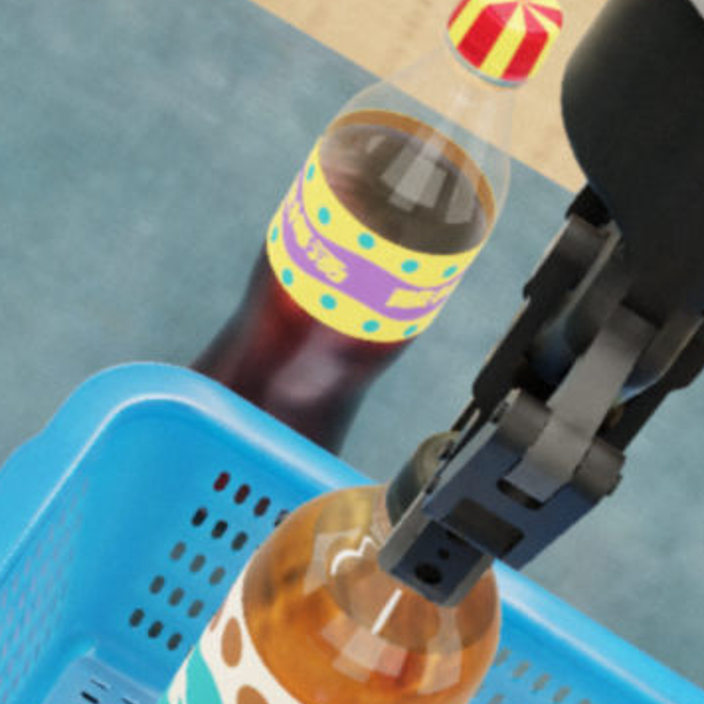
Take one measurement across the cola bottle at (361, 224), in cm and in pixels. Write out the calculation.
True size ≈ 6.2 cm
Opposite edges: (292, 184), (458, 282)
Apparent size = √((458 − 292)² + (282 − 184)²) = 193 px
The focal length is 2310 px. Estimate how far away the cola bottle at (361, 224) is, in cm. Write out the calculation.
Distance = focal length × true size / apparent size = 2310 × 6.2 / 193 = 74.2 cm
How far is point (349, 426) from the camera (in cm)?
81.0
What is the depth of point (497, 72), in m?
0.69
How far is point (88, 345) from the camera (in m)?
0.87
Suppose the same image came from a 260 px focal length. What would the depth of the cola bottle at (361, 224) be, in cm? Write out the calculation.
Distance = focal length × true size / apparent size = 260 × 6.2 / 193 = 8.4 cm
